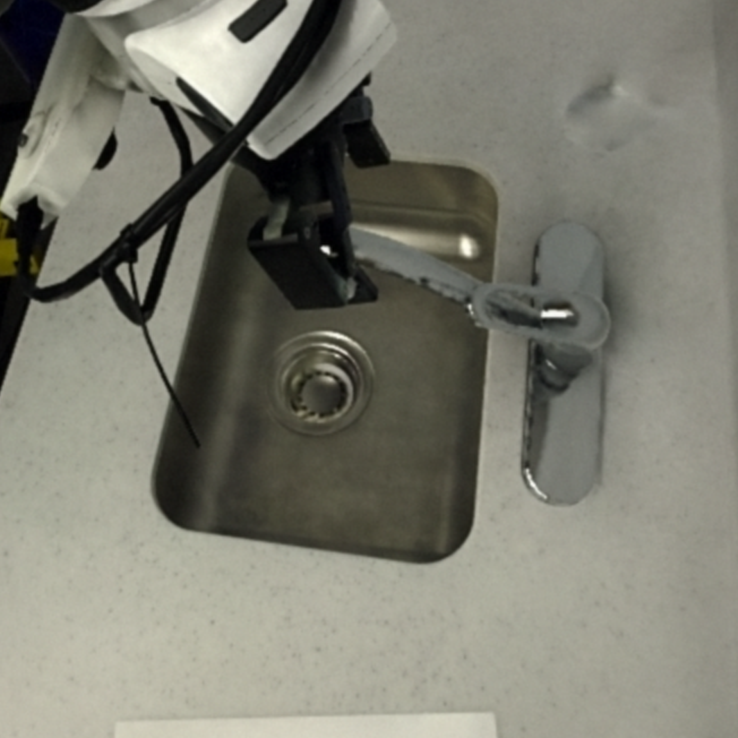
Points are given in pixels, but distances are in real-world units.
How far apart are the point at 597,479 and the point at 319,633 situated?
249mm

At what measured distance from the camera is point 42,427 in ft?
2.163

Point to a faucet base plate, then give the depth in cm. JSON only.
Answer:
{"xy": [563, 457], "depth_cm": 63.1}

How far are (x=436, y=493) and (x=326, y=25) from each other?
0.599 m

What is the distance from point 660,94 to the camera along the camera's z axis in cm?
76.9

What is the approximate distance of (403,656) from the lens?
0.593 m

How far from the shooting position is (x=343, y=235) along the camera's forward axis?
0.381m

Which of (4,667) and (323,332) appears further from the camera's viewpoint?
(323,332)

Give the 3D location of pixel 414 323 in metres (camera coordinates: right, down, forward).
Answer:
(0.049, -0.051, 0.852)

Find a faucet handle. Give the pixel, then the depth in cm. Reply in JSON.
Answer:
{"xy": [590, 323], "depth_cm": 57.3}

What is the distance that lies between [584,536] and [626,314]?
198 mm

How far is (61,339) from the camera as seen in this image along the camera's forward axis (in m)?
0.687

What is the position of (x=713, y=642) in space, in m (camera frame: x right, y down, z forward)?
(0.252, 0.199, 0.594)

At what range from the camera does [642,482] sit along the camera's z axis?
0.636 metres

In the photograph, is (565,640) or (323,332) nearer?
(565,640)

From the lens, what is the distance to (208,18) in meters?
0.255

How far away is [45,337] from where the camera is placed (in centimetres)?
68.8

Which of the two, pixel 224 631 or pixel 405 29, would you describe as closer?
pixel 224 631

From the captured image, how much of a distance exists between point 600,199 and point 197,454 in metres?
0.462
